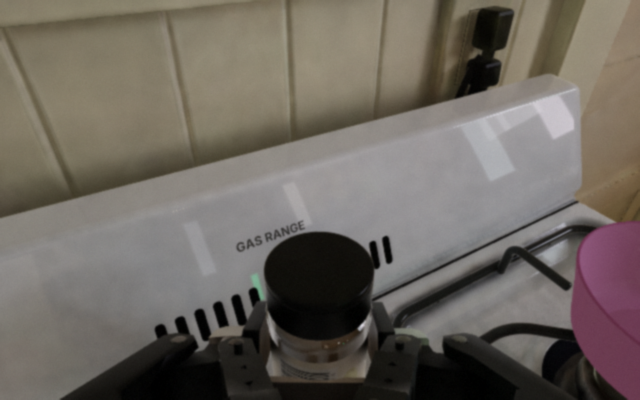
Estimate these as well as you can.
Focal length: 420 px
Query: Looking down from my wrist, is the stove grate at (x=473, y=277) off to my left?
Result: No.
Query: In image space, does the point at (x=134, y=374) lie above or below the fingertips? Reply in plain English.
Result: The point at (x=134, y=374) appears below the fingertips in the image.
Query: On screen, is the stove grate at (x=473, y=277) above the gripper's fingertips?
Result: Yes.
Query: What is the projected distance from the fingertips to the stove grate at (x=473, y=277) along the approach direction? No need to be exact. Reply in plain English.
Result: Still 12cm.
